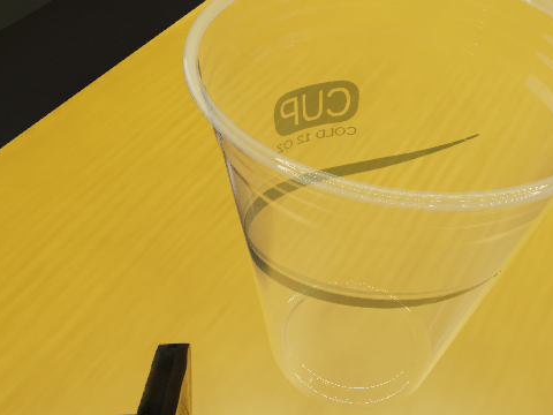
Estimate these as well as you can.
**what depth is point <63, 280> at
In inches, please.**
Estimated at 9.5 inches.

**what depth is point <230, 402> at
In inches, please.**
Estimated at 8.3 inches.

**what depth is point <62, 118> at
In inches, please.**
Estimated at 12.1 inches.

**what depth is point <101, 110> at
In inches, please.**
Estimated at 12.3 inches.

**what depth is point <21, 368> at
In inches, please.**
Estimated at 8.5 inches.

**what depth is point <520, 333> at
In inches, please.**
Estimated at 9.2 inches.

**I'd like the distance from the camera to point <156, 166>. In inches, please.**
I'd say 11.3 inches.

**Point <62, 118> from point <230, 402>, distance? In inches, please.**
It comes to 6.4 inches.

